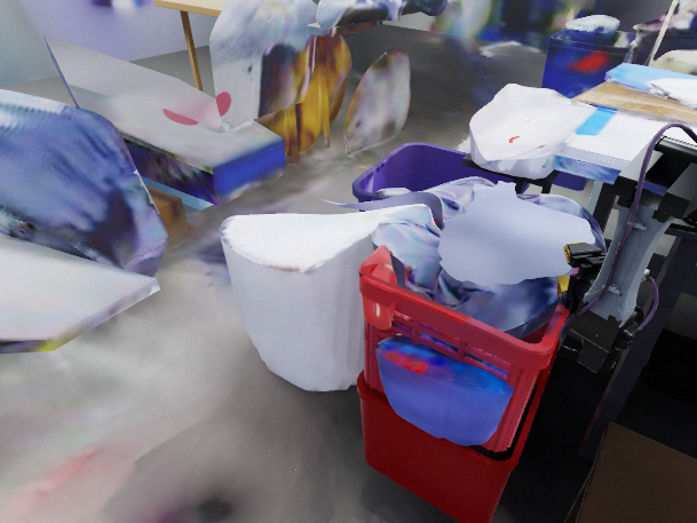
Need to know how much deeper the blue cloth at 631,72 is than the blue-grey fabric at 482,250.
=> About 70.7 centimetres.
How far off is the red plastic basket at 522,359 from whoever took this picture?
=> About 77.0 centimetres.
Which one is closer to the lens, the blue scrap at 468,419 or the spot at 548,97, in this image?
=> The blue scrap at 468,419.
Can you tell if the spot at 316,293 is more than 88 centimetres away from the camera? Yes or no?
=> Yes.
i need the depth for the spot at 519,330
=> About 97.3 centimetres.
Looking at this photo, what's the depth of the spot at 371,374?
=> About 107.4 centimetres.
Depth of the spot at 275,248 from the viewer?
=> About 123.9 centimetres.
